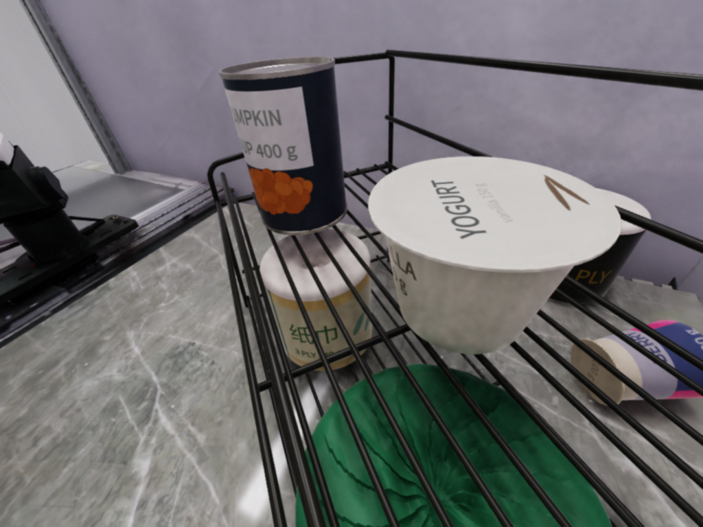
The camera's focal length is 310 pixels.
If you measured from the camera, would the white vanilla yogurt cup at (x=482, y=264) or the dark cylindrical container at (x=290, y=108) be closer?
The white vanilla yogurt cup
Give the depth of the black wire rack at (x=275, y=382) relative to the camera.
114 mm
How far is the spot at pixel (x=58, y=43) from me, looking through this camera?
604 mm
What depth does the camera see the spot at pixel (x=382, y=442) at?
136 mm
